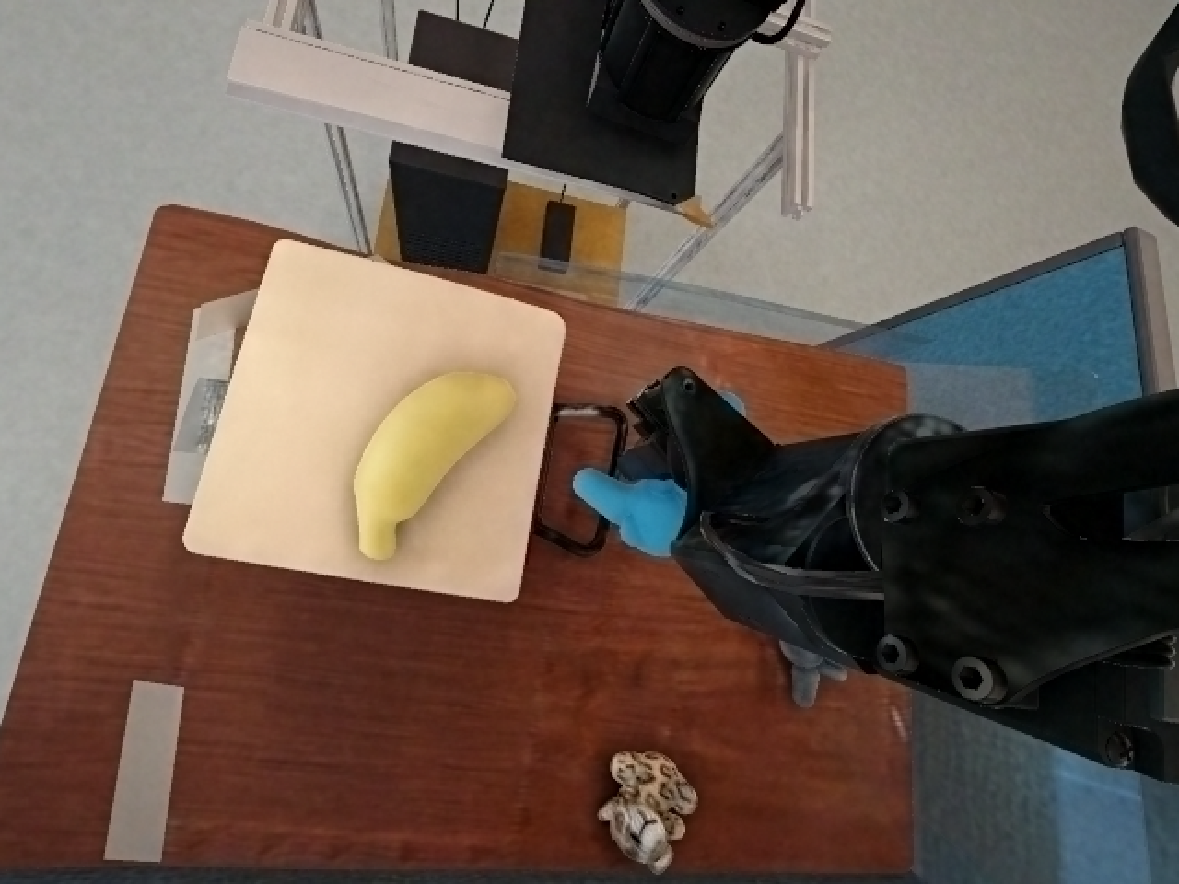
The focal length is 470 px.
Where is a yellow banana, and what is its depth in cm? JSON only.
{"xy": [441, 428], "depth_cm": 20.3}
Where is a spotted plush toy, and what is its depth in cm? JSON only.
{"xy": [647, 785], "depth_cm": 29.7}
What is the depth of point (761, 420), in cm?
38.5
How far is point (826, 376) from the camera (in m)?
0.404
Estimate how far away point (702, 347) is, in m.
0.385
